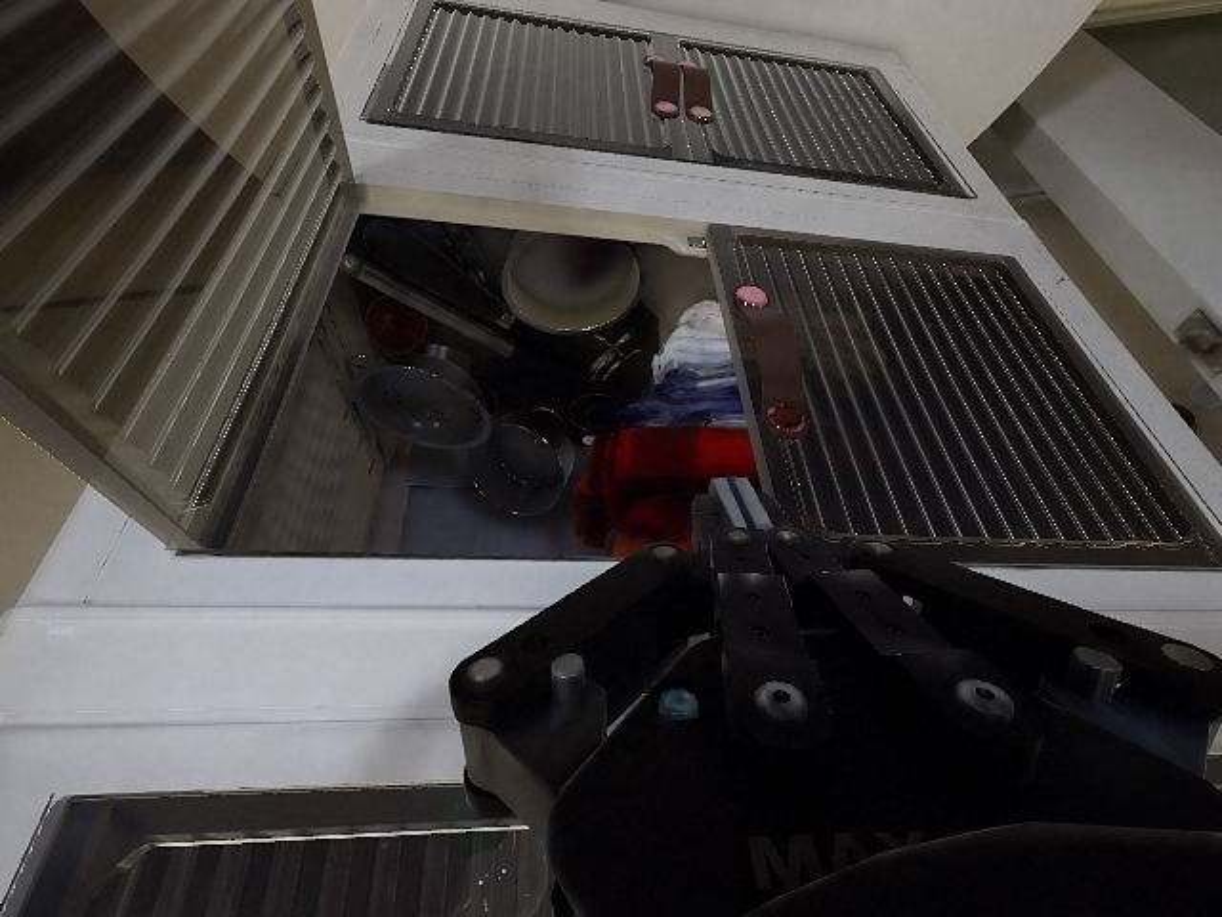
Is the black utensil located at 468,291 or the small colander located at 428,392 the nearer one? the black utensil
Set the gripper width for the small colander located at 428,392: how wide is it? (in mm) ~93 mm
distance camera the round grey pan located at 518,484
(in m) ~0.480 m
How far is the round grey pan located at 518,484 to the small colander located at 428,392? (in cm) ~11.4 cm
